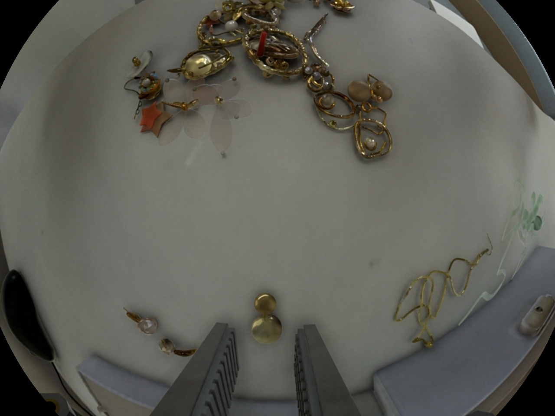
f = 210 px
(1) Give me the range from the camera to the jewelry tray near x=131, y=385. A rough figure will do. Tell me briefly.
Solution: Somewhere near 8 cm.
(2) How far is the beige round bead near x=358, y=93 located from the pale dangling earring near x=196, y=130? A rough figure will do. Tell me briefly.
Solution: ~8 cm
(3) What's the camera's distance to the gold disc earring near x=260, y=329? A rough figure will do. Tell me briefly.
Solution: I'd estimate 8 cm.
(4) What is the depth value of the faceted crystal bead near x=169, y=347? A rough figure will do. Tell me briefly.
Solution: The depth is 8 cm.
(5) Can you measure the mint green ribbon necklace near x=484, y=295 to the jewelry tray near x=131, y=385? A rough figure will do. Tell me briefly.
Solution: ~25 cm
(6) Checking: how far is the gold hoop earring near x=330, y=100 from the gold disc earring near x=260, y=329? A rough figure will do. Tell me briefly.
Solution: It's about 11 cm.
